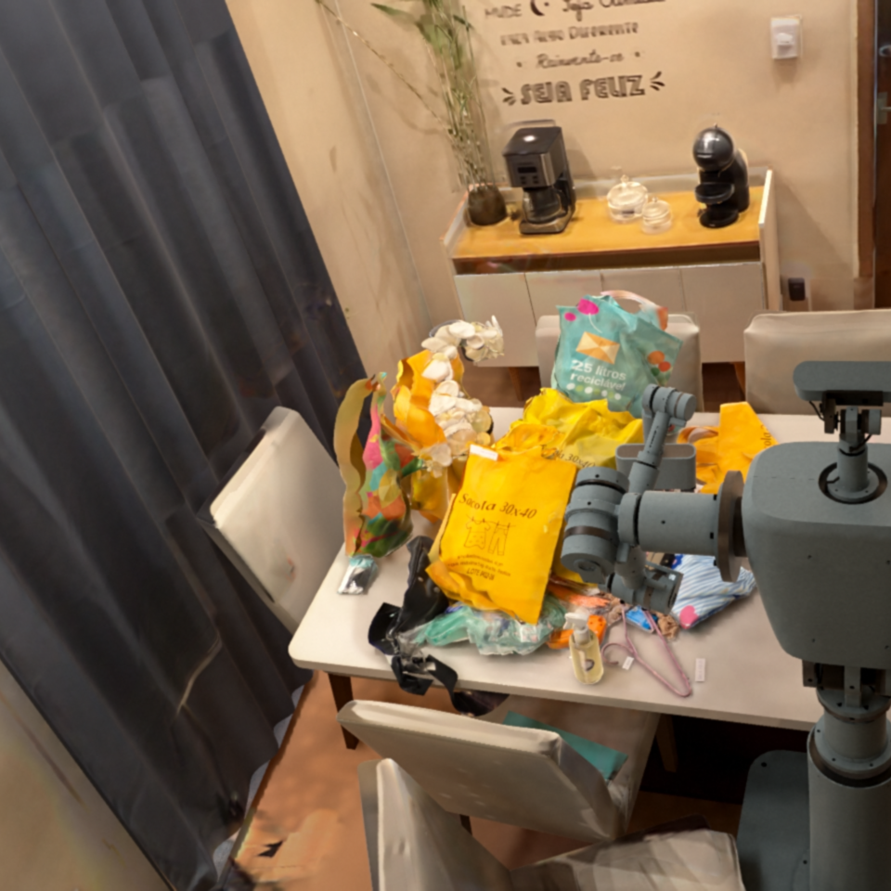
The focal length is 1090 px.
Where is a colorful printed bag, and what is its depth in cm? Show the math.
Position in the image: (379, 478)
Opposite edges: (370, 377), (389, 554)
Size in the image = √((389 - 370)² + (554 - 377)²) = 178 px
True size ≈ 41.6 cm
Depth = focal length · true size / size in the image = 1090 · 41.6 / 178 = 254.7 cm
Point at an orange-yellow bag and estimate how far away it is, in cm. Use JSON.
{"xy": [419, 419], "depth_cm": 243.4}
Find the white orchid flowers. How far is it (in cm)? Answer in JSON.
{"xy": [466, 432], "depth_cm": 245.8}
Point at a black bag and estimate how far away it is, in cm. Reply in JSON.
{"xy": [423, 604], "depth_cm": 235.0}
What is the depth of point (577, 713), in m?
2.531
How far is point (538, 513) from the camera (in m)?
2.326
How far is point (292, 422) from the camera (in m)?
2.871
